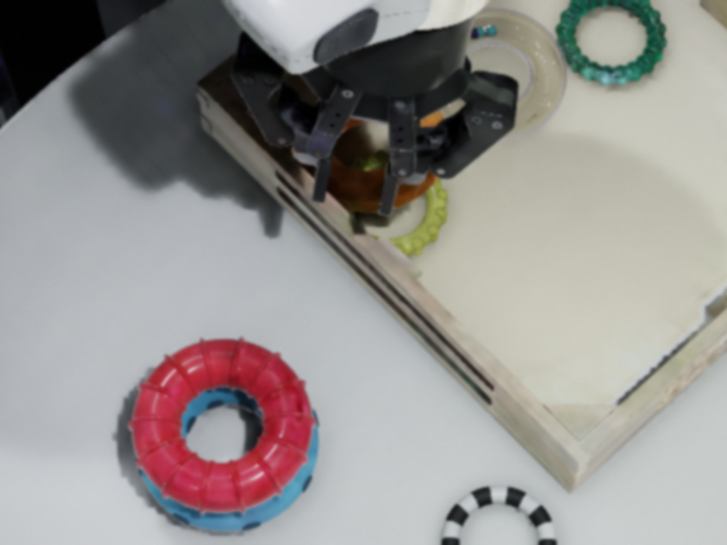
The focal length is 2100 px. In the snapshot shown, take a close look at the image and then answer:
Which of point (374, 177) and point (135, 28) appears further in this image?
point (135, 28)

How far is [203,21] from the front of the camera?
1.247 m

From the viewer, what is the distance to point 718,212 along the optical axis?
3.916 feet

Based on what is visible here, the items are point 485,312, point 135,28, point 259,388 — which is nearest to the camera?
point 259,388

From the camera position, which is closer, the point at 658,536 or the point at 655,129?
the point at 658,536

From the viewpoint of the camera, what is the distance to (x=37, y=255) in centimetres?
118.7

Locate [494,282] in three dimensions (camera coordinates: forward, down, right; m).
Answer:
(1.177, 0.006, 0.073)

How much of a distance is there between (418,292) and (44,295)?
216 millimetres

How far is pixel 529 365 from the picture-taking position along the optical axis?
45.54 inches

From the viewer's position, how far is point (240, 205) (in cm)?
119.9

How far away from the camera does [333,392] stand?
1153 millimetres

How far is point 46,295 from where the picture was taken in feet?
3.860

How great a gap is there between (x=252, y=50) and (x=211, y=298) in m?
0.221

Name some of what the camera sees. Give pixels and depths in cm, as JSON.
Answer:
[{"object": "striped ring", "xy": [473, 500], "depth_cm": 111.9}, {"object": "green ring", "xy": [577, 12], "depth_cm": 123.5}, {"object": "red ring", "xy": [237, 494], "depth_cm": 107.4}]

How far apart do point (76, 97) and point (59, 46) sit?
1.318 feet

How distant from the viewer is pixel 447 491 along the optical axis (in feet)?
3.710

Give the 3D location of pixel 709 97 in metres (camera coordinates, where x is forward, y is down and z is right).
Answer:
(1.223, -0.102, 0.202)

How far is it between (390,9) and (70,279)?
368 mm
